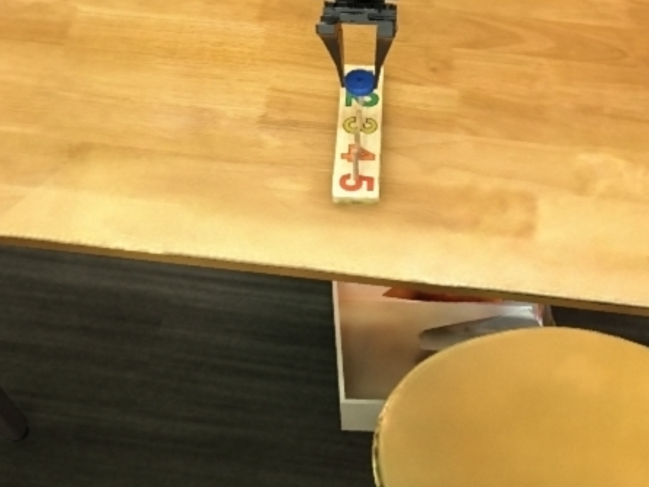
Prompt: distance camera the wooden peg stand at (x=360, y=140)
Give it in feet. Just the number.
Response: 3.6

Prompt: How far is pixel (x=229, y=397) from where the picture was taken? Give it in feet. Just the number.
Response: 5.8

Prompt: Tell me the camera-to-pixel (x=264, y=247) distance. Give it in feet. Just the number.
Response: 3.3

